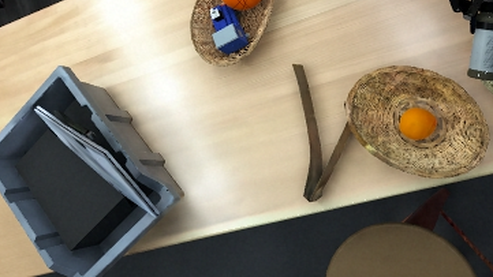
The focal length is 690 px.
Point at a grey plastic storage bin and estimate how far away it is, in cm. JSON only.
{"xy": [108, 126], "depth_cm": 133.5}
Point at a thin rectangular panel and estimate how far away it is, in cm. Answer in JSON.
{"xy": [90, 153], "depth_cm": 125.9}
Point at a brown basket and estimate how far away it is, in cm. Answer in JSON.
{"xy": [437, 85], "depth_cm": 119.1}
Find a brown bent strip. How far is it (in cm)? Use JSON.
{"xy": [316, 183], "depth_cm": 128.2}
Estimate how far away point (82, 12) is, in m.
1.589
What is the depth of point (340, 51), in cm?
130.6
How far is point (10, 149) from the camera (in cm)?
148.8
